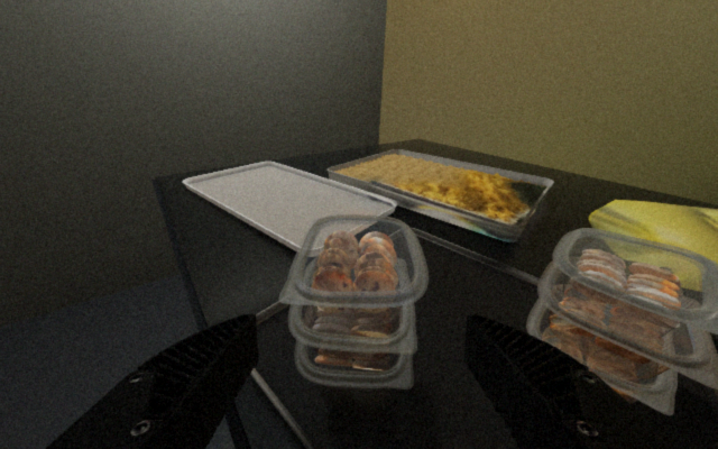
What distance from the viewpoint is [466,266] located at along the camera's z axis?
50.2 cm

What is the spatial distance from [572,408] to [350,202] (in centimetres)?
68.1

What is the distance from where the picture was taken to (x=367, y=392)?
0.296 metres

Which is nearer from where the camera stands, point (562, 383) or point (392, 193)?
point (562, 383)

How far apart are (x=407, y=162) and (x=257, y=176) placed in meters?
0.550

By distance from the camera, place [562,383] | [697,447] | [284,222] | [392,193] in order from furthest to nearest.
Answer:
[392,193]
[284,222]
[697,447]
[562,383]

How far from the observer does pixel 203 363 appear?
0.336ft

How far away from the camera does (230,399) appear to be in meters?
0.112

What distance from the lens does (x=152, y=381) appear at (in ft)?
0.295

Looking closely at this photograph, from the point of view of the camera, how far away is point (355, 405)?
0.283 metres

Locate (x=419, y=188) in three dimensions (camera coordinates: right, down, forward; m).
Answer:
(0.175, -0.106, 0.791)

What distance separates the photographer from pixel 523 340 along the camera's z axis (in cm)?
11.8

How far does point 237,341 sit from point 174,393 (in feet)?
0.093

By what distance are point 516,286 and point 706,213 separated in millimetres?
579

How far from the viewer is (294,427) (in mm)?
255

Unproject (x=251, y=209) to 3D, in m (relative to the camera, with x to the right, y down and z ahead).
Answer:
(-0.274, -0.039, 0.695)

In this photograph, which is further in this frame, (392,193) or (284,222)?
(392,193)
